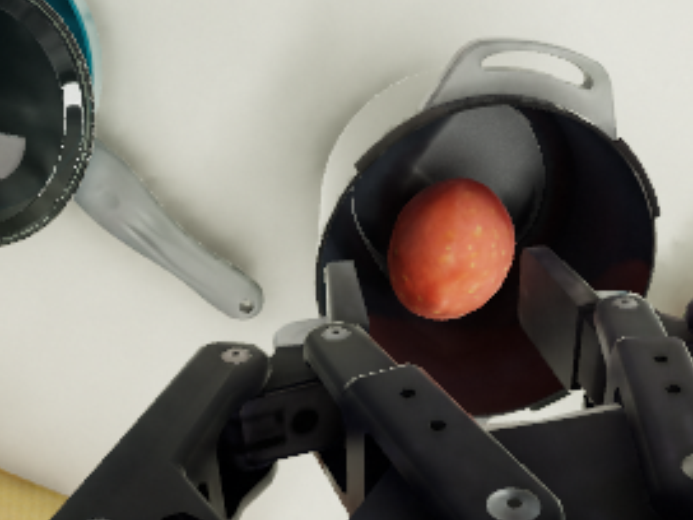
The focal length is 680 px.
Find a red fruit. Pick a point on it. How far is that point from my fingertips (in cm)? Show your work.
Where the fingertips would meet: at (434, 287), depth ≈ 16.9 cm
Red fruit: at (449, 261), depth ≈ 23.8 cm
Ahead = object depth - fingertip depth = 23.8 - 16.9 = 6.9 cm
Right of the fingertips ≈ 2.0 cm
Down from the fingertips ≈ 0.3 cm
Distance = √(ahead² + right² + down²) = √(6.9² + 2.0² + 0.3²) = 7.2 cm
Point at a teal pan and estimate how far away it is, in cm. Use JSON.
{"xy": [161, 245], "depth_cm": 26.4}
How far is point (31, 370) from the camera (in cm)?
30.7
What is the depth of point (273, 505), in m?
0.331
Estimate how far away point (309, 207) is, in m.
0.289
